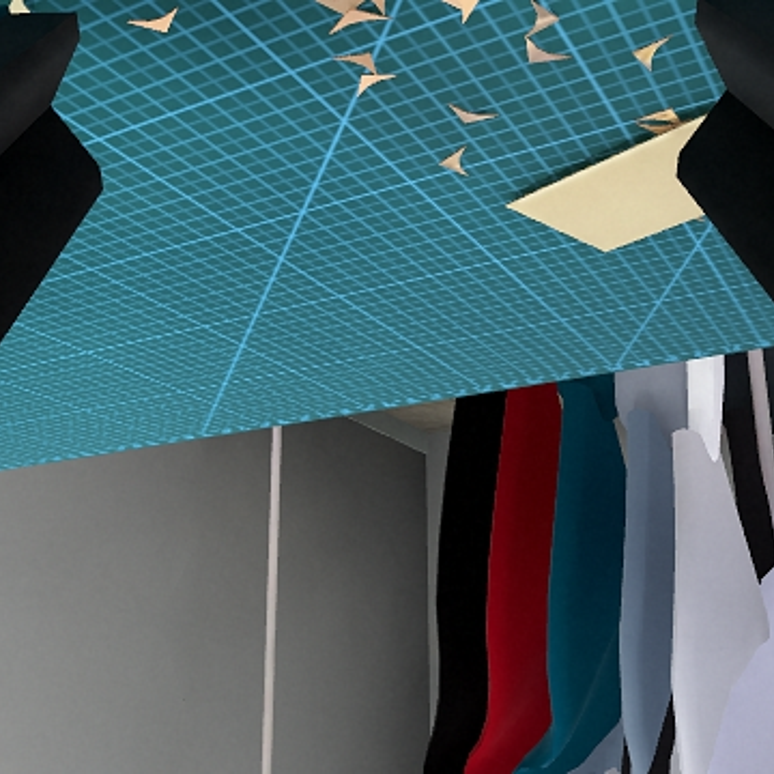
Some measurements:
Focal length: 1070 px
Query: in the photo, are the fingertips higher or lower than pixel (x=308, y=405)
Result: higher
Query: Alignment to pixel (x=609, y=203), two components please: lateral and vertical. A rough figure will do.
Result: 5 cm to the right and 6 cm down
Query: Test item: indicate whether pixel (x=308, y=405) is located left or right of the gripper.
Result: left
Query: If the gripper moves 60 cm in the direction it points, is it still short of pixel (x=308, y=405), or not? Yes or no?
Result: no
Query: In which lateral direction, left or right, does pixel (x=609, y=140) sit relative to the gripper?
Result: right
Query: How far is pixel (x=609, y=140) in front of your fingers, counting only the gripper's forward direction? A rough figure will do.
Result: approx. 10 cm
